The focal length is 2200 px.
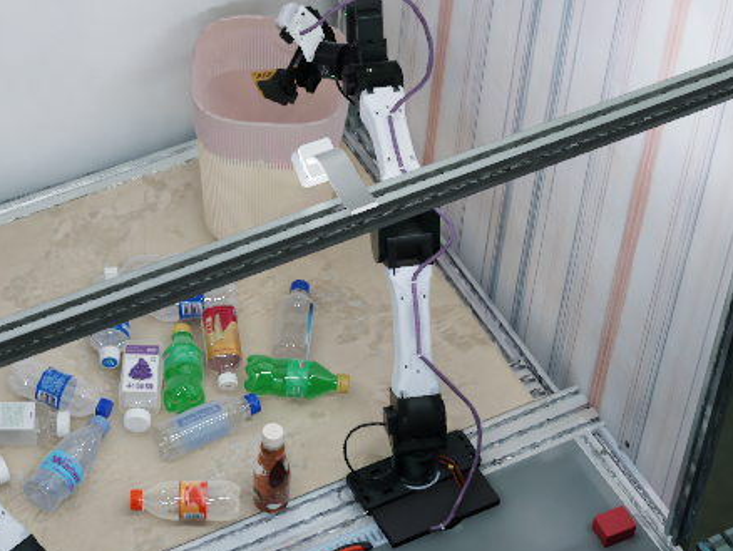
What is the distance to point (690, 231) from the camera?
9.750 feet

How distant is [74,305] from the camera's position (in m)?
2.206

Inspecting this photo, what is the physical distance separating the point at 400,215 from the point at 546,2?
0.874 m

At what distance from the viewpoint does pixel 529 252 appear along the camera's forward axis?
3428mm

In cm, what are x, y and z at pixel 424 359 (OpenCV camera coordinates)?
(8.3, 12.0, 316.3)

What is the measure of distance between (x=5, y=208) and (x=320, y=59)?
659 millimetres

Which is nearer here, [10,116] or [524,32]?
[524,32]

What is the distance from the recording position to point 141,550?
3.181 meters

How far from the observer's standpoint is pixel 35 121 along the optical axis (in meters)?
3.606

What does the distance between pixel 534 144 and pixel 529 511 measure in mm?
1012

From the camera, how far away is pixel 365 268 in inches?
140.64

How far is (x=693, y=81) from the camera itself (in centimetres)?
247.4

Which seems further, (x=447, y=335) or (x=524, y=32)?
(x=447, y=335)

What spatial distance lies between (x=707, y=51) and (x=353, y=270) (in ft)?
3.083

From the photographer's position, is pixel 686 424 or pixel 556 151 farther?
pixel 686 424

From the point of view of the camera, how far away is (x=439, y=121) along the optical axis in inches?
140.50

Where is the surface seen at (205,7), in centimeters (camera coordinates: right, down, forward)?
(-26.4, -43.8, 360.6)
